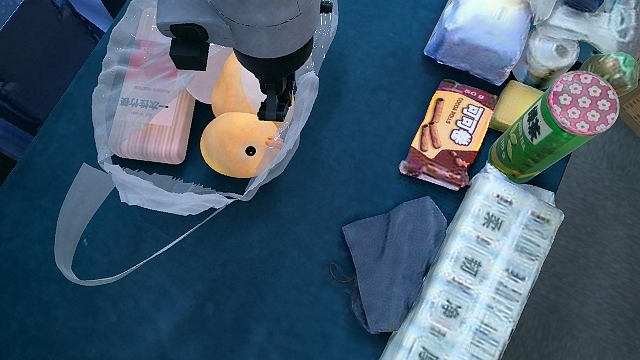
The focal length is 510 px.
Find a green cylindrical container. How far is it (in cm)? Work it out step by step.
Pixel: (546, 145)
Endpoints: (515, 121), (555, 161)
Size in the image = sqrt((555 - 515)**2 + (161 - 121)**2) = 57 px
Real size ~ 6.9 cm
Distance = focal length * real size / size in the image = 510 * 6.9 / 57 = 61.7 cm
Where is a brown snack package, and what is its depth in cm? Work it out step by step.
Pixel: (432, 162)
Endpoints: (421, 124), (480, 145)
Size in the image = sqrt((480 - 421)**2 + (145 - 124)**2) = 63 px
Real size ~ 8.7 cm
Distance = focal length * real size / size in the image = 510 * 8.7 / 63 = 70.4 cm
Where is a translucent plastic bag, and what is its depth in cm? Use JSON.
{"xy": [146, 69], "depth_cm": 70.0}
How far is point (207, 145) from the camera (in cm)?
65.1
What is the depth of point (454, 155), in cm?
70.5
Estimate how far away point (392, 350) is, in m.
0.621
